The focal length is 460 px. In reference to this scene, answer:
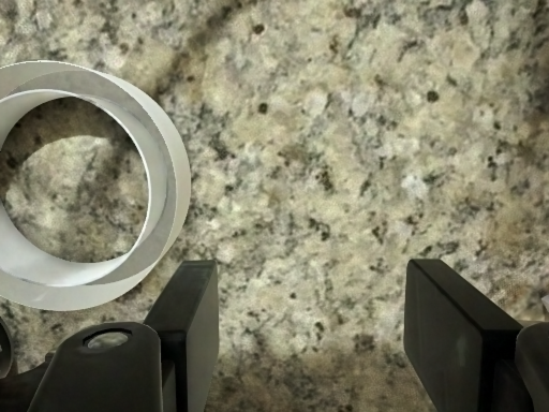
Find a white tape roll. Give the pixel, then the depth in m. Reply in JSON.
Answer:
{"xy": [103, 284], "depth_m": 0.185}

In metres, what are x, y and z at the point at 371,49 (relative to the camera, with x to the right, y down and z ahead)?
(0.042, -0.068, 0.198)

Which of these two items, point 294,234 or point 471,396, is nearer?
point 471,396

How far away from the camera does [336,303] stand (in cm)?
21.9

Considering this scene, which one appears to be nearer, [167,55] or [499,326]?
[499,326]

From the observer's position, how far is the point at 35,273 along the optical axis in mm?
192

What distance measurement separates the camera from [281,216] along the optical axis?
211 millimetres

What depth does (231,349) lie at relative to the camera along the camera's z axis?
22.3 cm

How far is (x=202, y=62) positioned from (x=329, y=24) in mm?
57

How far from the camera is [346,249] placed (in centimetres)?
21.4

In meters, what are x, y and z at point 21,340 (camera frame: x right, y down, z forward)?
(-0.123, 0.065, 0.222)

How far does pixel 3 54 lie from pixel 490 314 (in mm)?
214

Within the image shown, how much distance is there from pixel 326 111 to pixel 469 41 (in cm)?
6.8

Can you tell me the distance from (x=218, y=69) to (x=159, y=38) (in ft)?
0.093

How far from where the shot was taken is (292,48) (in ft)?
0.649

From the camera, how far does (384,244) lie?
214mm

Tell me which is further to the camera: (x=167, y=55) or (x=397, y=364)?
(x=397, y=364)

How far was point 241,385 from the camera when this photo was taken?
8.92 inches
